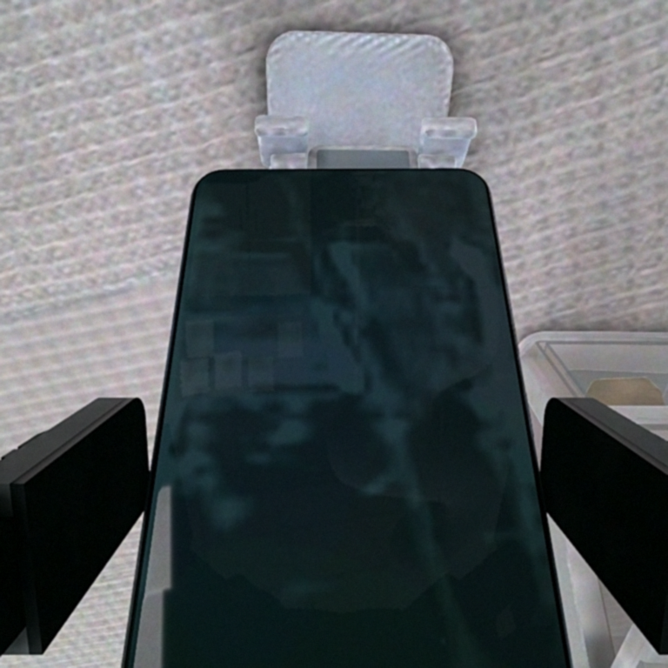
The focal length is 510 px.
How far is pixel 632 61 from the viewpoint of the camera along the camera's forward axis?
18.4cm

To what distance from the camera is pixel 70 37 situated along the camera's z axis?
18.4 centimetres

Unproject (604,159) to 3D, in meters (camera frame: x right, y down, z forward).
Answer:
(0.107, -0.069, 0.200)

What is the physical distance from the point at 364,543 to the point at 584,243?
179 mm

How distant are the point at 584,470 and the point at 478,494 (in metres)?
0.02

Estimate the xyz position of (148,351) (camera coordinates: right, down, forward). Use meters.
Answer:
(-0.089, 0.009, 0.243)

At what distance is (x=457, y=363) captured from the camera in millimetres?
104

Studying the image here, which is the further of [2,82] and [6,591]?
[2,82]

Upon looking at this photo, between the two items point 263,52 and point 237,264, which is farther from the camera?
point 263,52

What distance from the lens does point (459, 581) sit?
0.09 metres

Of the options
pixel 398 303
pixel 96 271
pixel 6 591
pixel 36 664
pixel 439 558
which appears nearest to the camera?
pixel 6 591

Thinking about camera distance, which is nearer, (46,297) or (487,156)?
(487,156)

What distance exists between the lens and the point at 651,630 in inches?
2.46

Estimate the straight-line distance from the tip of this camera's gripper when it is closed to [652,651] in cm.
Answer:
11.2

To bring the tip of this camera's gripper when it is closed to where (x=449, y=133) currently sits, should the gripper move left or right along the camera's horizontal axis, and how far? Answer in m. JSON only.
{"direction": "right", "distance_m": 0.030}

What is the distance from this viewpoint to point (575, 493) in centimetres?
8.2

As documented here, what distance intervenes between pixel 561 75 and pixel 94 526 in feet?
0.67

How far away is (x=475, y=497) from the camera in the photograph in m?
0.09

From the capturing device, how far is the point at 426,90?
0.18m

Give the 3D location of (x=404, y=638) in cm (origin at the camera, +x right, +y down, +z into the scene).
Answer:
(1.2, 5.0, 8.3)

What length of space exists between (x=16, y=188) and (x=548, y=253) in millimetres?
224

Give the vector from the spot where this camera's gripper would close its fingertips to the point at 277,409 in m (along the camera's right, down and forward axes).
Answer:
(-0.013, -0.006, 0.003)

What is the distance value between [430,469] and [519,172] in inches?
5.95

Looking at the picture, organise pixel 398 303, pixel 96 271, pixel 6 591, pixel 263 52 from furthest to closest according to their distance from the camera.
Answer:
pixel 96 271
pixel 263 52
pixel 398 303
pixel 6 591

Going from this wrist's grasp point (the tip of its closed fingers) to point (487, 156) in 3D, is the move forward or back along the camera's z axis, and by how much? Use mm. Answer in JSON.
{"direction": "forward", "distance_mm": 103}

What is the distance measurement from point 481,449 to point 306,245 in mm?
58

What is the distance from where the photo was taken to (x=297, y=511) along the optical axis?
0.301 ft
